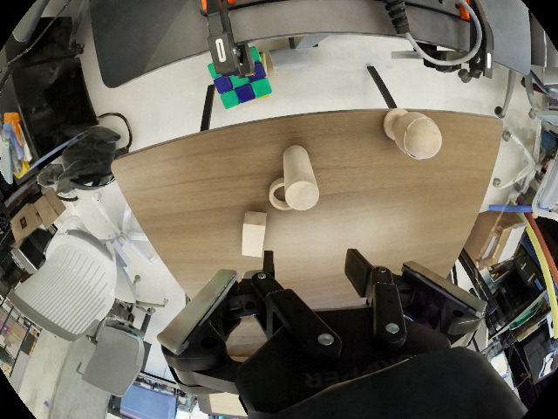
depth reading for pixel (156, 53) - 16.2cm.
the backpack located at (85, 171) or the wooden arch block located at (252, 219) farther away - The backpack.
further back: the wooden ring located at (276, 183) or the wooden column located at (295, 168) - The wooden ring.
the wooden egg cup located at (398, 126) depth value - 19.3cm.
real distance the wooden column located at (295, 168) to the wooden egg cup located at (398, 126) - 11.8cm.
pixel (144, 166) range from camera - 26.2cm.
